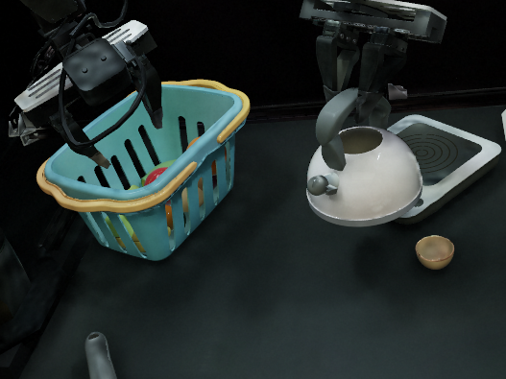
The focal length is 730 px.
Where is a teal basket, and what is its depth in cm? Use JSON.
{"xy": [197, 158], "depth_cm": 86.6}
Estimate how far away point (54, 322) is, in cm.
85.2
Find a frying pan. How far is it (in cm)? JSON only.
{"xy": [104, 376], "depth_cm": 73.0}
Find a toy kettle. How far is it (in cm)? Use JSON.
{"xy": [382, 193], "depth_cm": 74.0}
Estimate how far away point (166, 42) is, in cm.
112.0
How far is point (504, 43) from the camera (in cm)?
105.0
